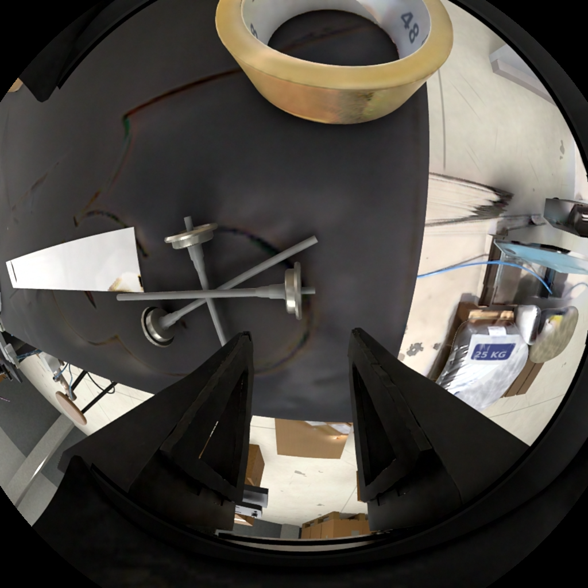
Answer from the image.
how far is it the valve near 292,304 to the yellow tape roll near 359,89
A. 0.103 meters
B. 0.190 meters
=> A
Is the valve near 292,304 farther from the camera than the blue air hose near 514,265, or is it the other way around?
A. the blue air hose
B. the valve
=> A
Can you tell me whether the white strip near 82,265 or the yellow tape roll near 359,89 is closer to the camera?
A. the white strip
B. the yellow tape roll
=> B
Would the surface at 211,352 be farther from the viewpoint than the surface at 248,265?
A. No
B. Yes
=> B
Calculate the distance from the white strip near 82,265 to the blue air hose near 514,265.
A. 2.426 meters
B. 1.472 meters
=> B
